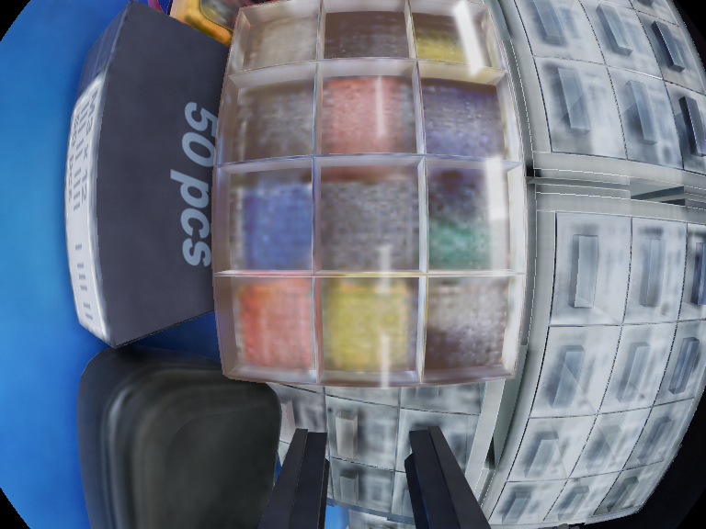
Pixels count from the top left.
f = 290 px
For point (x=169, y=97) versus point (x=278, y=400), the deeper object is point (x=278, y=400).
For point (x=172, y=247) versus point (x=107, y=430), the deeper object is point (x=172, y=247).
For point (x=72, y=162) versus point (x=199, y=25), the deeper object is point (x=199, y=25).
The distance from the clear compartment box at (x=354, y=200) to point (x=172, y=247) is 0.076 m.
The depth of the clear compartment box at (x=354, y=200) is 0.107 m.
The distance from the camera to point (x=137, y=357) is 0.095 m.
